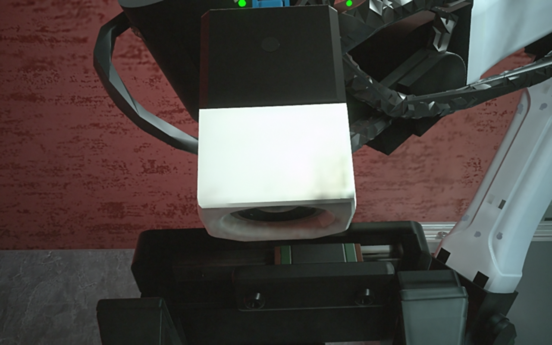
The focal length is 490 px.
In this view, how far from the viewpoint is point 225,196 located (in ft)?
0.296

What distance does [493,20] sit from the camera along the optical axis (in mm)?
269

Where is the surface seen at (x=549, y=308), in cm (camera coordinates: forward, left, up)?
(61.4, -34.6, -17.2)

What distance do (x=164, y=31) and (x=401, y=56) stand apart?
0.112 metres

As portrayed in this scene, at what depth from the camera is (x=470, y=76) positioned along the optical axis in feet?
0.888

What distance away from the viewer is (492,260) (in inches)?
15.97

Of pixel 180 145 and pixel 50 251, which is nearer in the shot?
pixel 180 145

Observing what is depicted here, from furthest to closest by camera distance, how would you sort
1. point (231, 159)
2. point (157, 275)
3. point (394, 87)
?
point (394, 87) → point (157, 275) → point (231, 159)

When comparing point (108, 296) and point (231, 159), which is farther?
point (108, 296)

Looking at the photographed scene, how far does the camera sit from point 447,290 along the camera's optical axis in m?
0.147

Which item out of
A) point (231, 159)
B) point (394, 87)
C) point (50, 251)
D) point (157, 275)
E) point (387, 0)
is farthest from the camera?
point (50, 251)

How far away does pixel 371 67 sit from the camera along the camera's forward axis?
234 millimetres

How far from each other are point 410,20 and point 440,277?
137mm

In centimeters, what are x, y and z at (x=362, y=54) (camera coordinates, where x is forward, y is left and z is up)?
(23.9, -4.2, 5.8)

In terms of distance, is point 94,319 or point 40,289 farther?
point 40,289

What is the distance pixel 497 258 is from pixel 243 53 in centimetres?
37.3

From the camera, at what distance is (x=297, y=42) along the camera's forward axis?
0.333 feet

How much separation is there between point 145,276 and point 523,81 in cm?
19.4

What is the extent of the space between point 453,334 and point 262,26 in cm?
10.2

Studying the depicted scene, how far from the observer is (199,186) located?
0.091 meters

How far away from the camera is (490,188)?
41.6 centimetres

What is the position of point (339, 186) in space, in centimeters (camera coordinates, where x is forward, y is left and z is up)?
(9.1, -1.2, -0.3)

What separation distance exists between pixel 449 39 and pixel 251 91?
160mm
